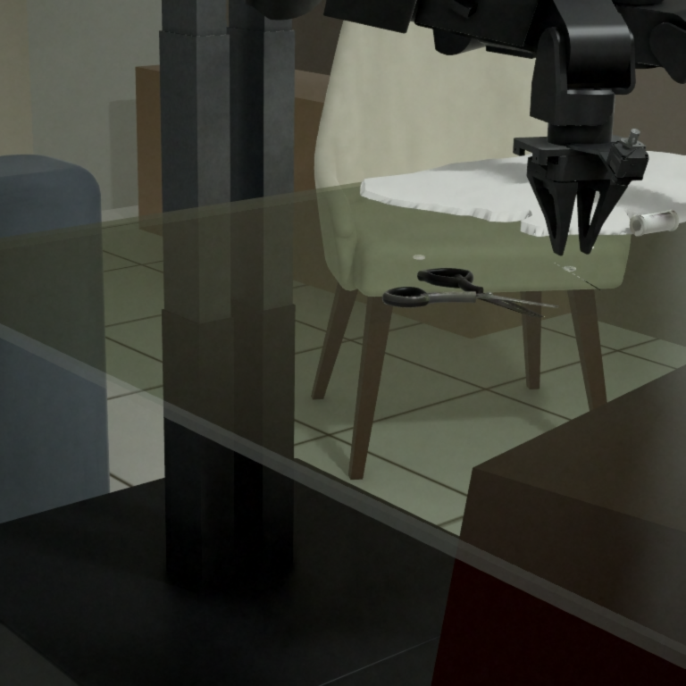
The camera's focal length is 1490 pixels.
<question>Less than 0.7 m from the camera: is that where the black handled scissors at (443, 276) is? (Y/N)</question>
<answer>N</answer>
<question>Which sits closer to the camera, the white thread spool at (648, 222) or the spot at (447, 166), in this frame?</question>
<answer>The white thread spool at (648, 222)</answer>
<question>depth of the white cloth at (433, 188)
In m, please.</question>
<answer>1.6 m</answer>
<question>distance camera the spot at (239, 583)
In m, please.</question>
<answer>1.9 m</answer>
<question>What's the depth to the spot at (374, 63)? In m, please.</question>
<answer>3.1 m</answer>
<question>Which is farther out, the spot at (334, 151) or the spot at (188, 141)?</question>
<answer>The spot at (334, 151)</answer>
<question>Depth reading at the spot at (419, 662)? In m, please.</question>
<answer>1.8 m</answer>
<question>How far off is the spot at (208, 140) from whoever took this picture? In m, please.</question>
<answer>1.7 m</answer>
